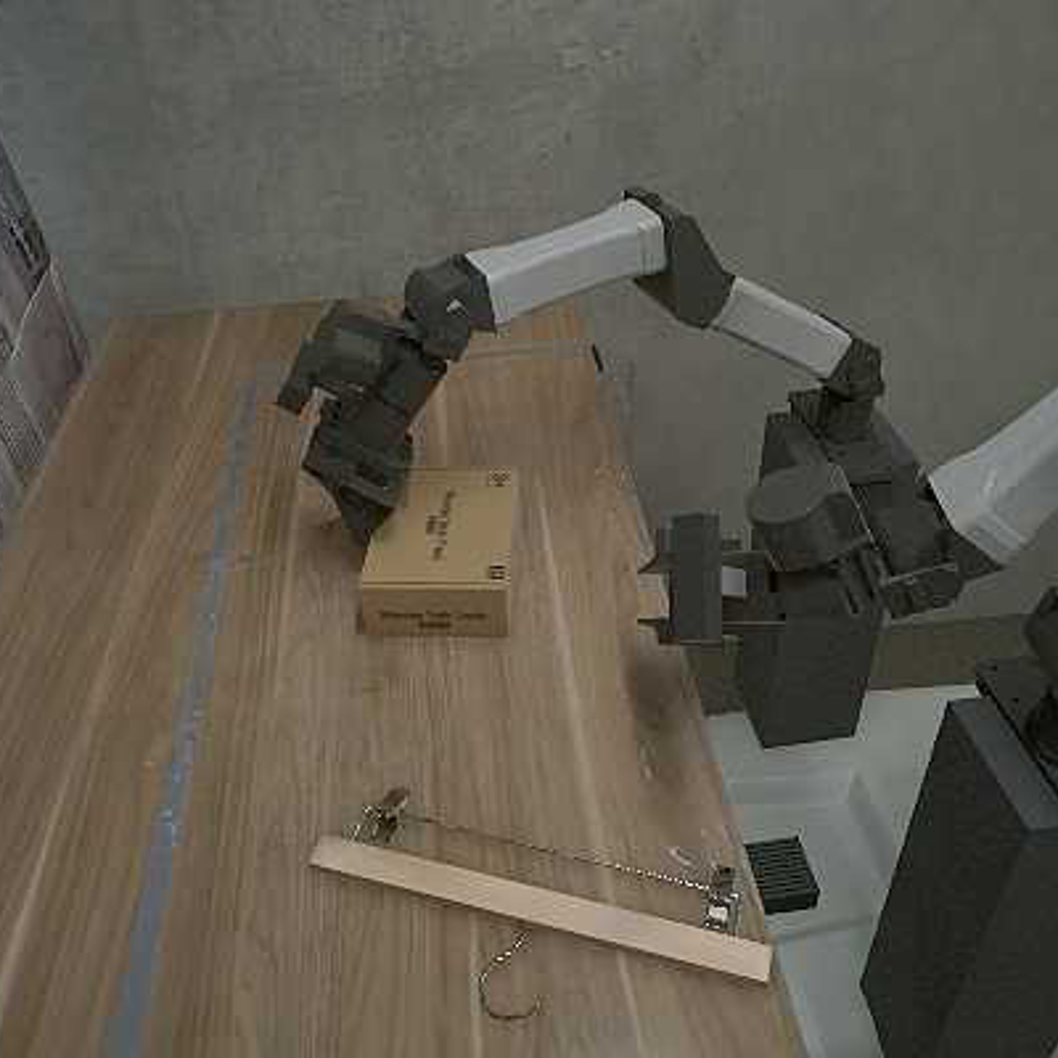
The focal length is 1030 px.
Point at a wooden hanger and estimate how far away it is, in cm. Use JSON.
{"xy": [628, 932], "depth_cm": 74.6}
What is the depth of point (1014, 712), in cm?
89.7
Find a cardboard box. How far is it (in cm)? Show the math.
Position in the image: (458, 554)
Edge pixels: (367, 552), (515, 552)
Span in the image = 515 - 367 = 148 px
Actual span ~ 14.7 cm
Distance = focal length * actual span / span in the image = 1030 * 14.7 / 148 = 102.3 cm
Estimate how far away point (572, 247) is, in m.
0.951
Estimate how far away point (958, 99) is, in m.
1.544
